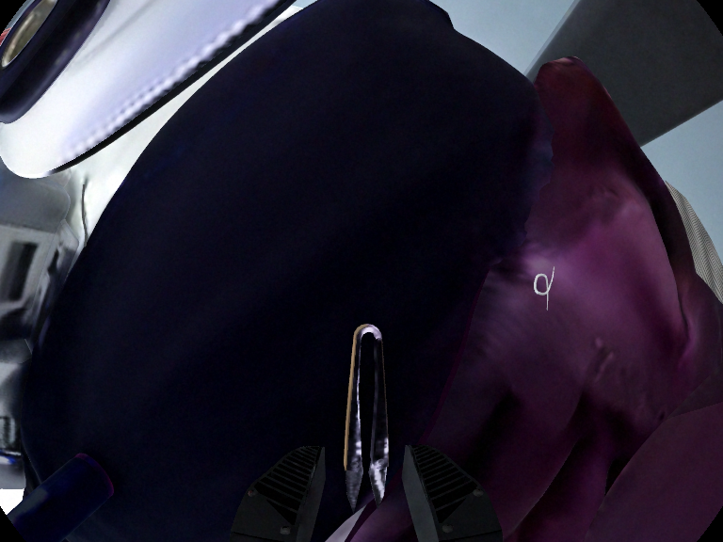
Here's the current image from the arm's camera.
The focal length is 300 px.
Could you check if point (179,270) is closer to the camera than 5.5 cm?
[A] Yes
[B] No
B
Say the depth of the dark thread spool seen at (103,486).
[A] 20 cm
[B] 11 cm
B
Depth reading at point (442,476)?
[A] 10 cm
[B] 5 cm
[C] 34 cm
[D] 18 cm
A
